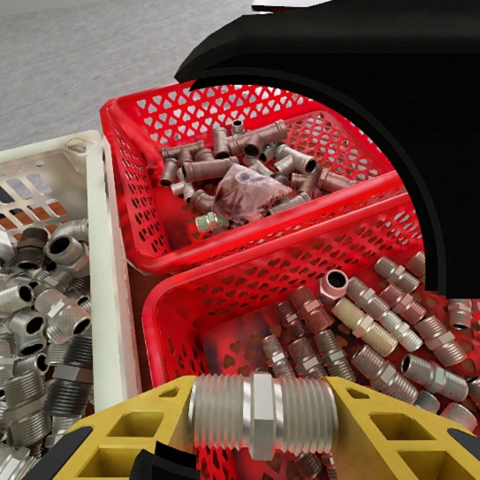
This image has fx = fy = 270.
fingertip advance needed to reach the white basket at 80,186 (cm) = 18.9
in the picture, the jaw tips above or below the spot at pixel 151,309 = below
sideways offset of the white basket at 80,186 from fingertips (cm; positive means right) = -16.1
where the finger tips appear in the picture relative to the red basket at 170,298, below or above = below
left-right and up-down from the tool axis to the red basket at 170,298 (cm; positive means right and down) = (-5.7, 2.7)
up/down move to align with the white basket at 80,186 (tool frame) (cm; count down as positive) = -3.6
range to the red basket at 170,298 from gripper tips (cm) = 11.5
